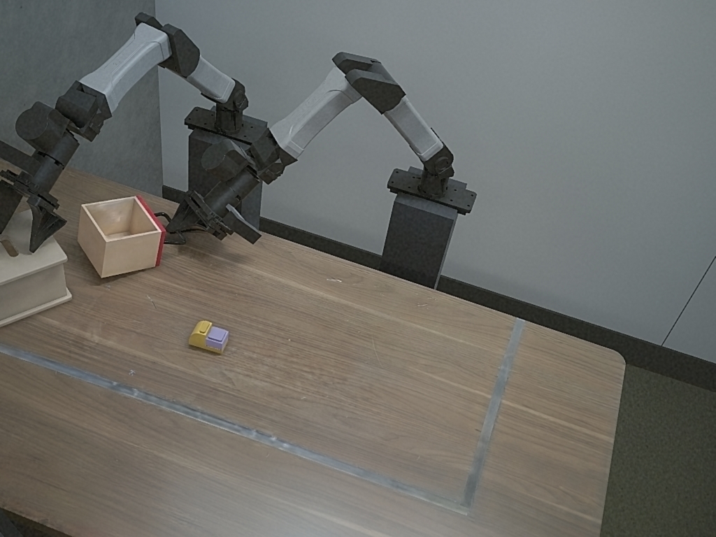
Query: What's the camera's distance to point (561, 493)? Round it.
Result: The depth of point (561, 493) is 1.5 meters.
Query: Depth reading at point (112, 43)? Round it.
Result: From the viewpoint of this photo, point (112, 43) is 2.4 meters away.
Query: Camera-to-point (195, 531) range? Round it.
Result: From the lens, point (195, 531) is about 1.3 meters away.
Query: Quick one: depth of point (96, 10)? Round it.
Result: The distance from the camera to point (96, 10) is 2.3 meters.
